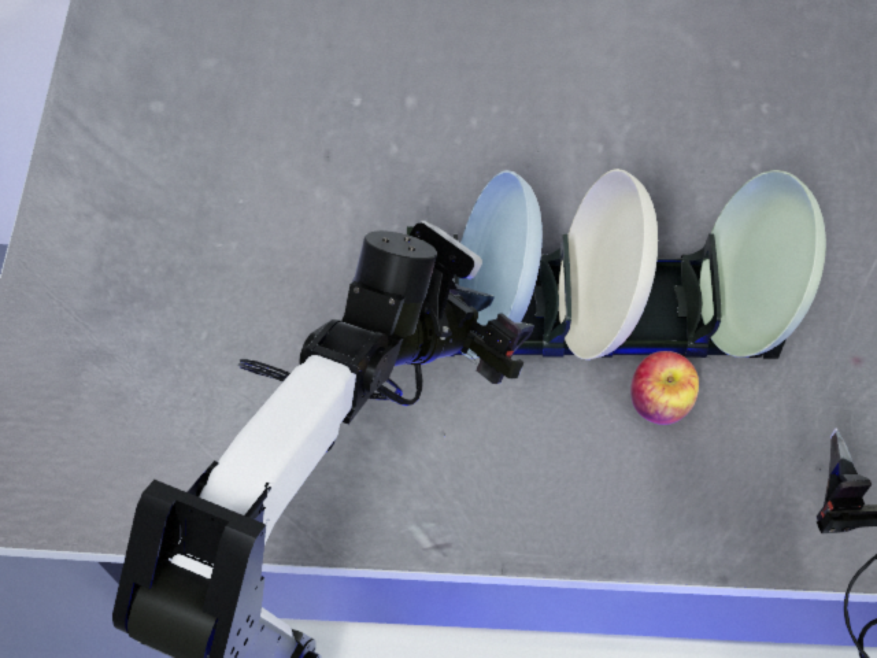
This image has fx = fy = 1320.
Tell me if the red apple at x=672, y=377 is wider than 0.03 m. Yes.
